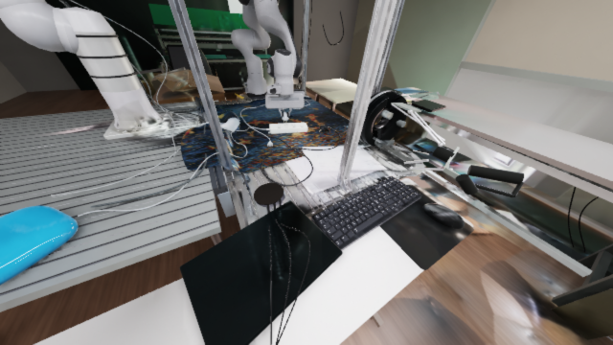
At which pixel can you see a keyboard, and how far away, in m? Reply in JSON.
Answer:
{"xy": [375, 207], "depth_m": 0.579}

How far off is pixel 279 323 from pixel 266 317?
0.102 ft

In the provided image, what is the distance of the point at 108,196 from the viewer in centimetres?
47.7

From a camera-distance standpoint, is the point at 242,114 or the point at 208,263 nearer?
the point at 208,263

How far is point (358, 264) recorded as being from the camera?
0.454 metres

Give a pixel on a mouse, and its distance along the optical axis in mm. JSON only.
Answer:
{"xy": [448, 216], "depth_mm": 546}

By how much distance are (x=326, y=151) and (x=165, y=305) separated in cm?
70.6

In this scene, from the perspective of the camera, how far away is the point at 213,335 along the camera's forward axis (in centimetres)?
32.3

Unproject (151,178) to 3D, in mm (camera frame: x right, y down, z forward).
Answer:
(-469, 19, 541)

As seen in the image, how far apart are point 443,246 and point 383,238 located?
16.4 centimetres

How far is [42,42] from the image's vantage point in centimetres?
53.8

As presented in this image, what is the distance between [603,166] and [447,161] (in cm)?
100.5

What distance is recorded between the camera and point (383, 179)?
68.8 cm

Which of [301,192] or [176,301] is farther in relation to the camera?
[301,192]

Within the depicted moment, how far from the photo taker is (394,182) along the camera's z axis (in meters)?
0.670

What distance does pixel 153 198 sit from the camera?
0.479 m

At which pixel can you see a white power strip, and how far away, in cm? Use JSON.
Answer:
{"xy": [287, 126], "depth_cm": 97.1}

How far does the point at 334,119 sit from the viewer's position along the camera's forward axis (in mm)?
1165

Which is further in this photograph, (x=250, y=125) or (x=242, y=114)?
(x=242, y=114)

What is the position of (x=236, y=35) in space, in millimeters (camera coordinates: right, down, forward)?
(-443, -859, 1123)
